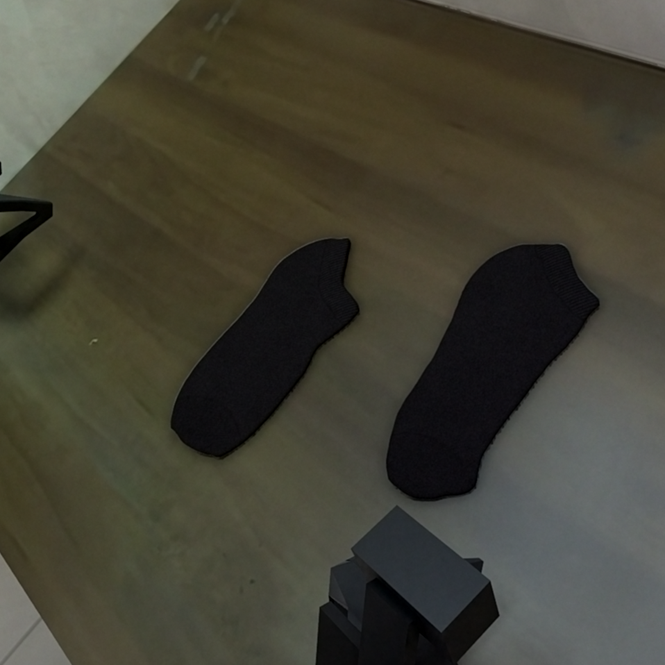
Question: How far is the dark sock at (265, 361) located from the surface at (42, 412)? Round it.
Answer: 21 cm

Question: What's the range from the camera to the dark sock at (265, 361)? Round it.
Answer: 55 cm

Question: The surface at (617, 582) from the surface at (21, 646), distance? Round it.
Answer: 132 cm

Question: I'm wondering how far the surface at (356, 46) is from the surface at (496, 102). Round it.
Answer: 17 cm

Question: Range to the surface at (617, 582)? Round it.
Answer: 40 cm

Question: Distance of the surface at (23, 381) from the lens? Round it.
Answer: 64 cm

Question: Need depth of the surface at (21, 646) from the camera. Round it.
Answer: 138 cm

